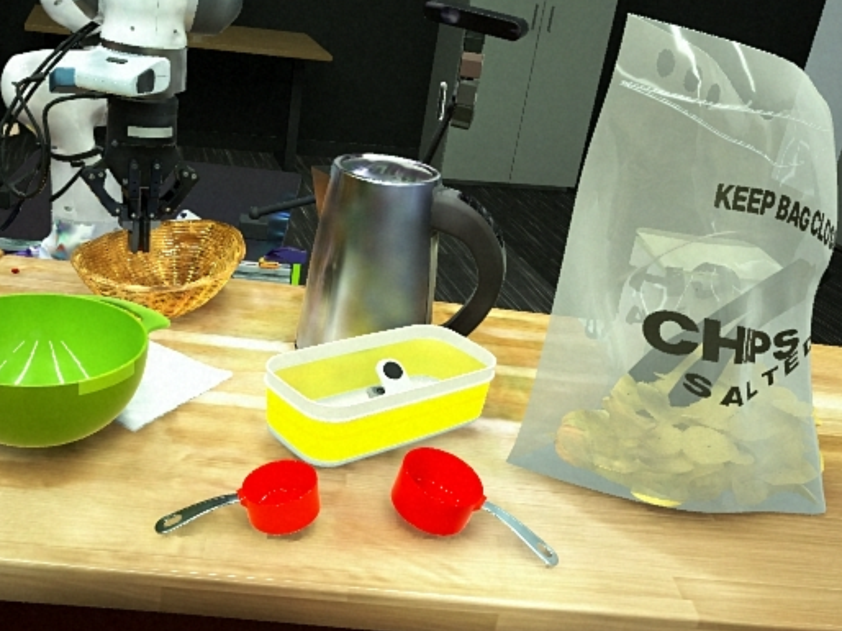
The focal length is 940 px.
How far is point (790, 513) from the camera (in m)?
0.896
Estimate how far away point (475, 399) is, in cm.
94.3
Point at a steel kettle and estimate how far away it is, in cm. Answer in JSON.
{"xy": [367, 253], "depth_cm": 97.2}
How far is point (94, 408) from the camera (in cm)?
78.1
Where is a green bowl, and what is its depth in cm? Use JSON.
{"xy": [92, 349], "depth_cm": 91.3}
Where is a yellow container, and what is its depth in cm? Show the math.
Pixel: (461, 372)
Edges: (267, 419), (494, 367)
Size in pixels = sqrt((494 - 267)^2 + (419 - 367)^2) = 233 px
True size ≈ 23.1 cm
Depth = focal length * true size / size in pixels = 940 * 23.1 / 233 = 93.2 cm
